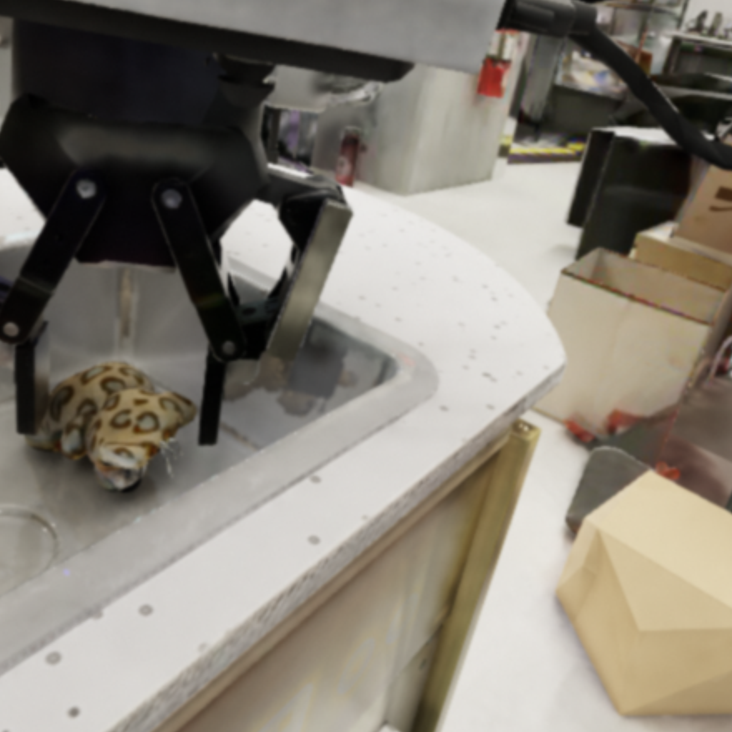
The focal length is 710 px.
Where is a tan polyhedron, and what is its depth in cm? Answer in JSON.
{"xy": [721, 616], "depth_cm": 73.2}
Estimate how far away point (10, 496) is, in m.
0.258
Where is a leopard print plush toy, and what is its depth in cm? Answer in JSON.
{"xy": [123, 398], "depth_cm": 26.0}
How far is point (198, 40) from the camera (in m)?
0.135
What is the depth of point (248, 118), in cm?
21.5
